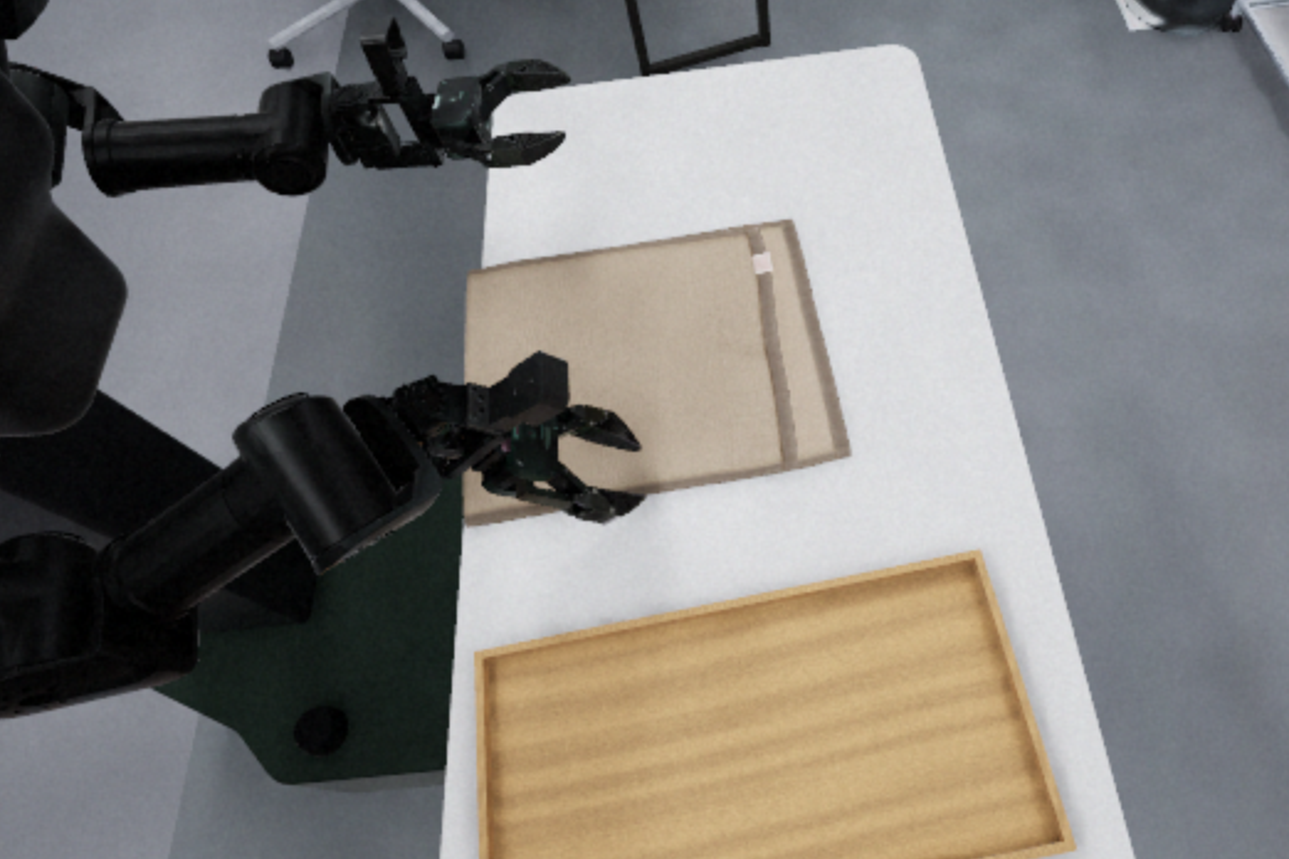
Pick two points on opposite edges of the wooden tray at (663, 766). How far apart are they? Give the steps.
Physical span ≈ 48.3 cm
Edge pixels: (494, 809), (1017, 703)
Apparent span = √((1017 - 494)² + (809 - 703)²) = 534 px
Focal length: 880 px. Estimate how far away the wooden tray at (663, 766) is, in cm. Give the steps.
Depth = focal length × physical span / apparent span = 880 × 48.3 / 534 = 79.6 cm
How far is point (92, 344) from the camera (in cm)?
77.2
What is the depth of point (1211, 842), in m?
1.423
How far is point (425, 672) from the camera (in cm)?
132.1
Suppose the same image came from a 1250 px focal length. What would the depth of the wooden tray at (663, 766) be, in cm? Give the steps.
Depth = focal length × physical span / apparent span = 1250 × 48.3 / 534 = 113.1 cm
